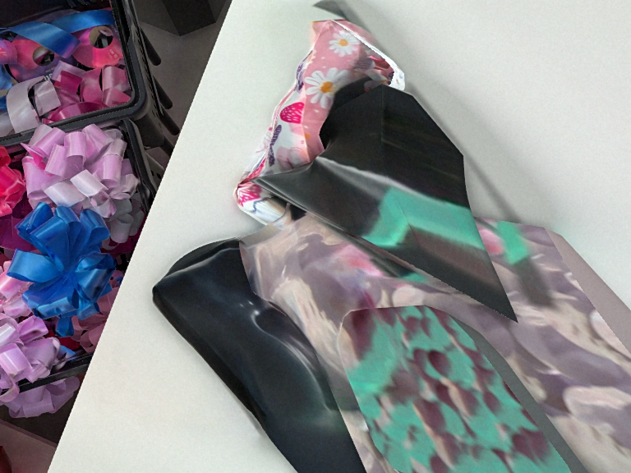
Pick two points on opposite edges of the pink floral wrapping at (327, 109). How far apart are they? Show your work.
Real span ≈ 18.9 cm
Endpoints: (255, 218), (371, 45)
Apparent span = √((371 − 255)² + (218 − 45)²) = 208 px
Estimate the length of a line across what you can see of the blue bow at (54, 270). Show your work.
Real span ≈ 12.7 cm
Endpoints: (23, 302), (104, 221)
Apparent span = √((104 − 23)² + (302 − 221)²) = 115 px
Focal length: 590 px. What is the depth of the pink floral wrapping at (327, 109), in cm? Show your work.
Depth = focal length × real span / apparent span = 590 × 18.9 / 208 = 53.6 cm
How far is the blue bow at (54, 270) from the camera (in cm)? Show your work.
Depth = focal length × real span / apparent span = 590 × 12.7 / 115 = 65.2 cm
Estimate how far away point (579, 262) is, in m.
0.496
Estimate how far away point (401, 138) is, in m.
0.497
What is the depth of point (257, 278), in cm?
48.0
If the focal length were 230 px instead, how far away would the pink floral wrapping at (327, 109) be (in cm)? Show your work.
Depth = focal length × real span / apparent span = 230 × 18.9 / 208 = 20.9 cm
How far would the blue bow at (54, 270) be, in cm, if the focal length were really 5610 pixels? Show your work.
Depth = focal length × real span / apparent span = 5610 × 12.7 / 115 = 619.5 cm
